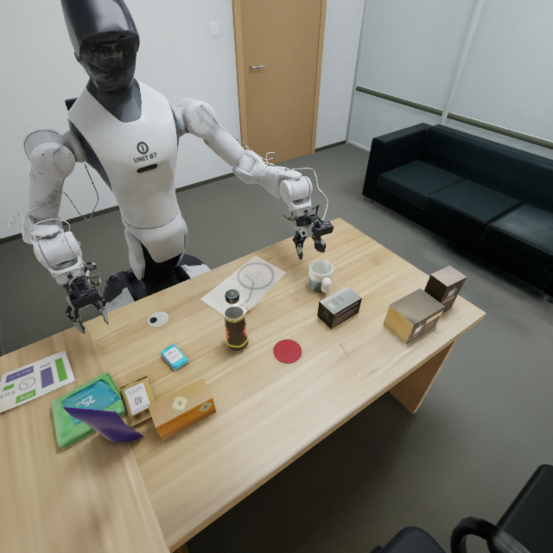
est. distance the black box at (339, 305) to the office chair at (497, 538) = 72.2 centimeters.
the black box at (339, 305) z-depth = 114.3 centimeters.
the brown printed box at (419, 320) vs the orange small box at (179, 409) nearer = The orange small box.
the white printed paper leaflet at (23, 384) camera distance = 100.0 centimeters.
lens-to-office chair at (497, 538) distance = 86.3 centimeters.
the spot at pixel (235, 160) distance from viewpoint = 135.8 centimeters.
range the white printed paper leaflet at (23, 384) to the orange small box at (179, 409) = 51.2 centimeters.
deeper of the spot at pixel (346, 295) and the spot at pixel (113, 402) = The spot at pixel (346, 295).
